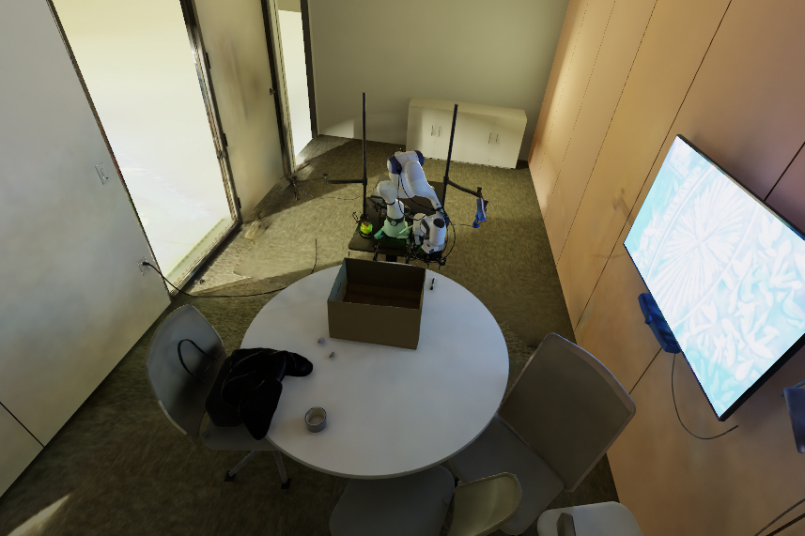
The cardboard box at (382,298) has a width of 0.51 metres.
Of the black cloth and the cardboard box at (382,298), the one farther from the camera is the cardboard box.
